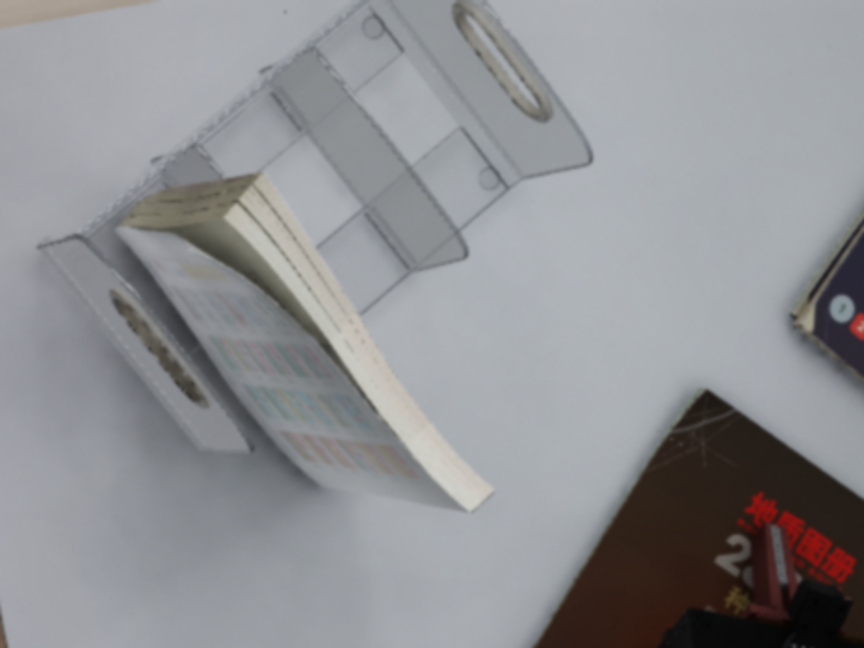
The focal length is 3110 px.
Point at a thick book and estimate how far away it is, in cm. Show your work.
Position in the image: (222, 273)
Opposite edges: (178, 186), (411, 502)
Apparent span = sqrt((411 - 178)**2 + (502 - 186)**2) = 393 px
True span ~ 19.5 cm
Depth = focal length * true span / apparent span = 3110 * 19.5 / 393 = 154.3 cm
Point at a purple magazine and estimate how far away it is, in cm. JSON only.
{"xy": [812, 286], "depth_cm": 177.7}
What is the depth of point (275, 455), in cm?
170.3
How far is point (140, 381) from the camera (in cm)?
168.0
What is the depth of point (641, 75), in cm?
175.5
